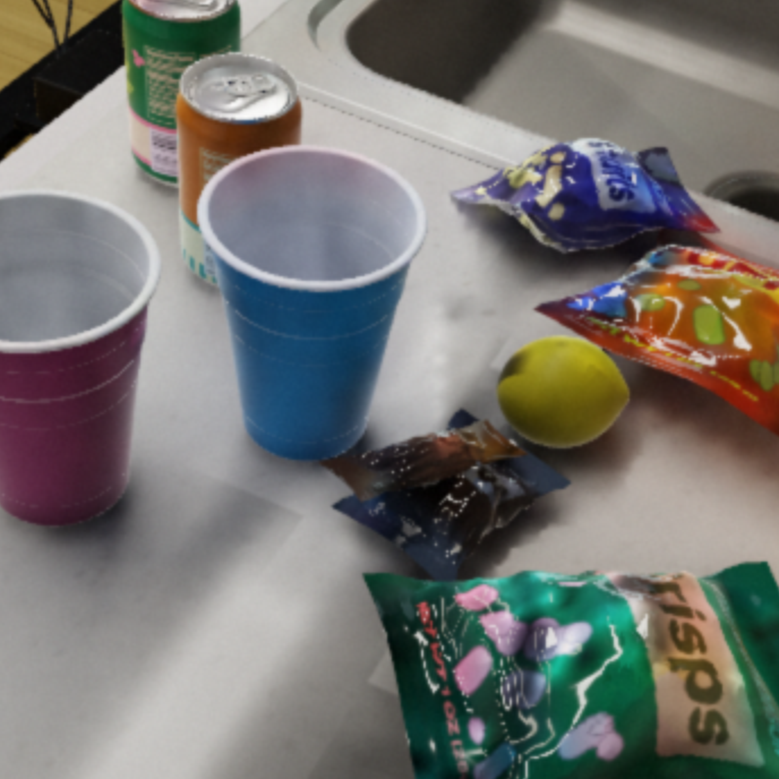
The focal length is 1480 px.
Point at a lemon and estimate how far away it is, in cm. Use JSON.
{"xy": [565, 404], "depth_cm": 66.5}
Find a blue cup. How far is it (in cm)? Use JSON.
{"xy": [315, 209], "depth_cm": 65.1}
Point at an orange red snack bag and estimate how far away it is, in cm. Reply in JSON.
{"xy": [689, 302], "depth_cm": 72.3}
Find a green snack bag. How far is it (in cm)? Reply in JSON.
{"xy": [512, 705], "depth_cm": 54.1}
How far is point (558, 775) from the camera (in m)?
0.519
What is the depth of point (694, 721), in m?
0.540
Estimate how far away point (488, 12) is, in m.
1.154
